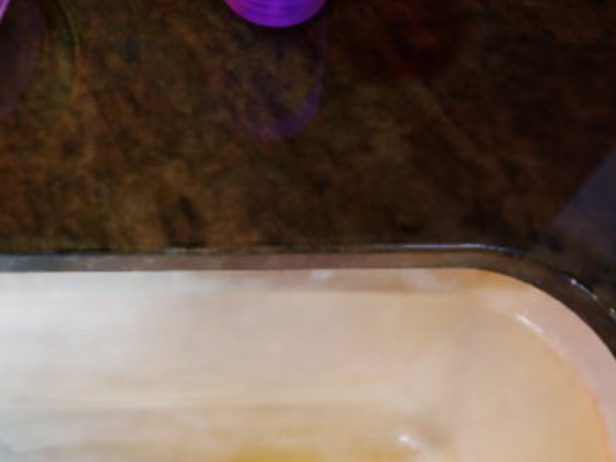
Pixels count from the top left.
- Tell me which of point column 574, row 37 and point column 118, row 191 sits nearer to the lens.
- point column 118, row 191
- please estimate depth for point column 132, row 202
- 31.0 centimetres
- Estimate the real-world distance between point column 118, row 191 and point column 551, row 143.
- 20.9 centimetres
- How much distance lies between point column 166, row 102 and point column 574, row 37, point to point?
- 21.9 centimetres
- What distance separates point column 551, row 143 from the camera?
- 35.3 centimetres
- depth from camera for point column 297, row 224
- 31.6 centimetres
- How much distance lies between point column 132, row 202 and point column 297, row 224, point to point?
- 7.4 centimetres
